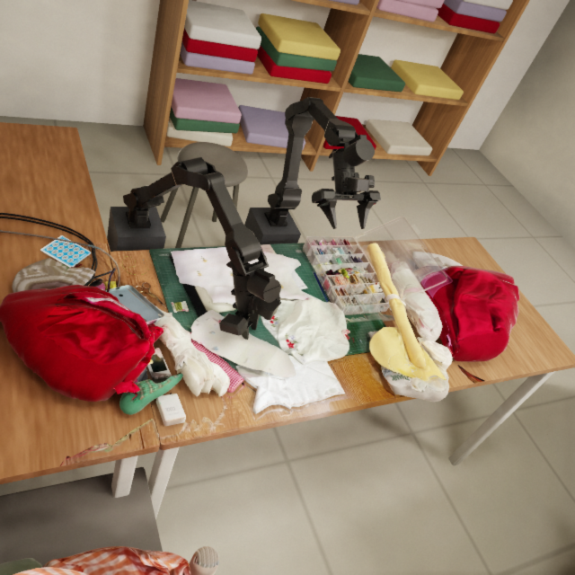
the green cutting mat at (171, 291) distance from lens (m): 1.51
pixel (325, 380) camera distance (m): 1.45
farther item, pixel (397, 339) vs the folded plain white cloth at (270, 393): pixel (397, 339)
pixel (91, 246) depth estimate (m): 1.51
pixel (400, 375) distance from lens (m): 1.48
